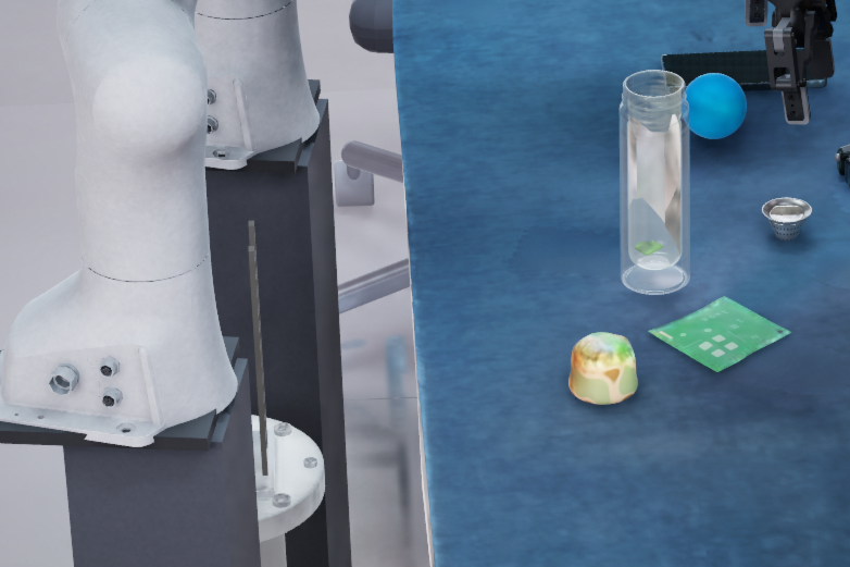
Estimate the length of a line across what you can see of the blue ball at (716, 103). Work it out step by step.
True span ≈ 6.3 cm
Endpoints: (713, 73), (720, 138)
Span in pixels = √((720 - 713)² + (138 - 73)²) = 65 px
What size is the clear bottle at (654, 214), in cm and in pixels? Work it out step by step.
True span ≈ 20.6 cm
Endpoints: (654, 69), (654, 294)
Span in pixels = 294 - 69 = 225 px
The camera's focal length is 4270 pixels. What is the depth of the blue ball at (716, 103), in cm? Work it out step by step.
Distance = focal length × true span / span in pixels = 4270 × 6.3 / 65 = 413.9 cm
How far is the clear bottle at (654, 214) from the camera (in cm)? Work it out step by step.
Distance = focal length × true span / span in pixels = 4270 × 20.6 / 225 = 390.9 cm
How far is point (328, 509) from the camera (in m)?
4.330
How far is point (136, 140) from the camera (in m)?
3.478
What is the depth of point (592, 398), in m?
3.714
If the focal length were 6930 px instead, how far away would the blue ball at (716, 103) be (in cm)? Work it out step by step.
Distance = focal length × true span / span in pixels = 6930 × 6.3 / 65 = 671.7 cm
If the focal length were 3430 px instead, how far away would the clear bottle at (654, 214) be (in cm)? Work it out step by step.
Distance = focal length × true span / span in pixels = 3430 × 20.6 / 225 = 314.0 cm
